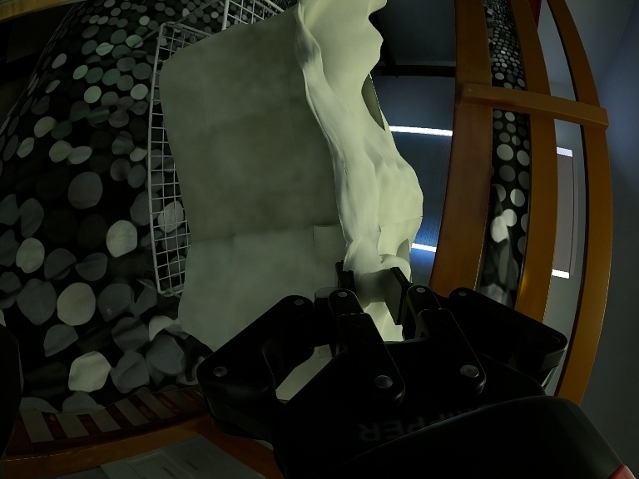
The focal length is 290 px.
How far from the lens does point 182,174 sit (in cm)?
24.5

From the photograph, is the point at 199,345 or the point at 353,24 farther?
the point at 199,345

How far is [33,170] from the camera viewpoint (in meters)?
0.400

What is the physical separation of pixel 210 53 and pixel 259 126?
93 millimetres

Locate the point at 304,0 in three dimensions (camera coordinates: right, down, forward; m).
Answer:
(-0.009, -0.145, 0.137)

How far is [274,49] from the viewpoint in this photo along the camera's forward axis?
213 millimetres

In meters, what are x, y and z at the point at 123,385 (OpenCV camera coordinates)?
(-0.479, 0.357, 0.547)

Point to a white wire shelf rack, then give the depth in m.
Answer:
(149, 169), 0.474 m

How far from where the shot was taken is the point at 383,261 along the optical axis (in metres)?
0.151

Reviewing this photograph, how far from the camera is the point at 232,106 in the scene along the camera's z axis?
0.217 metres

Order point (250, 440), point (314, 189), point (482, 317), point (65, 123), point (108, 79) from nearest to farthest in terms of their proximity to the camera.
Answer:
1. point (482, 317)
2. point (314, 189)
3. point (65, 123)
4. point (108, 79)
5. point (250, 440)

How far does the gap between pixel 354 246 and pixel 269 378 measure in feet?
0.292

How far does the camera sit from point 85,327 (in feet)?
1.589

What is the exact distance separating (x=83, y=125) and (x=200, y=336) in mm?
557

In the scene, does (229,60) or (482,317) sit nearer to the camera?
(482,317)

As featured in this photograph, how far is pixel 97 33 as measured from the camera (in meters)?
0.430

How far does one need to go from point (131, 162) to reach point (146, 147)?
0.053 m

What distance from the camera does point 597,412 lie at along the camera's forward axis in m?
0.814
